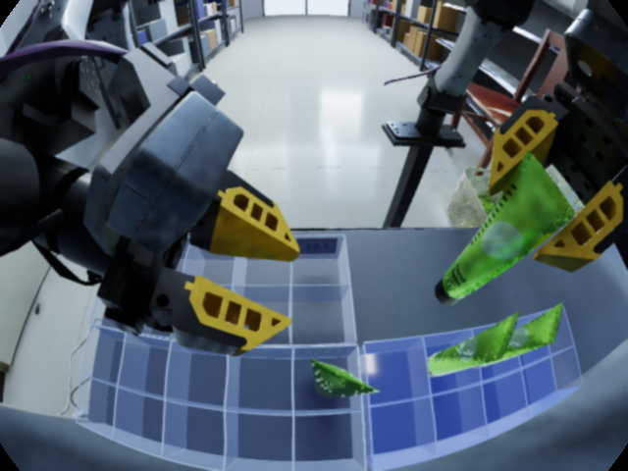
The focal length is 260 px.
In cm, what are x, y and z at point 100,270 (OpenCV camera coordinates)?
(-11.4, 1.9, 10.5)

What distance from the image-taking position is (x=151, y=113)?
6.3cm

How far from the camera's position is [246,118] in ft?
4.666

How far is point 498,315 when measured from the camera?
0.300 meters

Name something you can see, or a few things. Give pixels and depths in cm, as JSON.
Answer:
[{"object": "green tube", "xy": [507, 231], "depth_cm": 12.5}]

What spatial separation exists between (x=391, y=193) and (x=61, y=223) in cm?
108.6

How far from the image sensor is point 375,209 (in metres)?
1.005

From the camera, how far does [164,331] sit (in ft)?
0.430

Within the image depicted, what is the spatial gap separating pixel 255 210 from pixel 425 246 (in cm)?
29.5

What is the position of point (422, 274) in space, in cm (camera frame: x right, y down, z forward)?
(15.2, 5.4, 34.1)

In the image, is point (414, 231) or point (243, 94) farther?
point (243, 94)

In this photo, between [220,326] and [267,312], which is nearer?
[220,326]

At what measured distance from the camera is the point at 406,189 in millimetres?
695

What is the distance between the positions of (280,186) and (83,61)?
3.214 feet

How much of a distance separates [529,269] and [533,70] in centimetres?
125.7

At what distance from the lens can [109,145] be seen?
134.2 centimetres

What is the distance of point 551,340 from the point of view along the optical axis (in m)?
0.137

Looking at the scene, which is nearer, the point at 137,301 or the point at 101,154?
the point at 137,301
